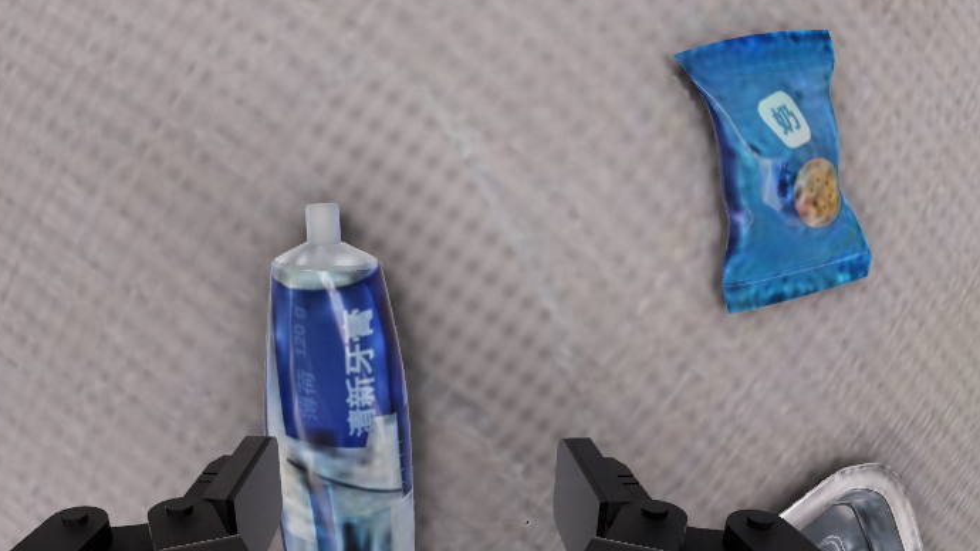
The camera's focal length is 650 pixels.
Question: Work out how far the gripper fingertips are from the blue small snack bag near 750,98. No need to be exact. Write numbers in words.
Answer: Seventeen centimetres.

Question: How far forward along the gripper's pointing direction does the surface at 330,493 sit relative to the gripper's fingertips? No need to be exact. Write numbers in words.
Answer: Six centimetres.

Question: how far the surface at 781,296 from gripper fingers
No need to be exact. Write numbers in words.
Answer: Sixteen centimetres.

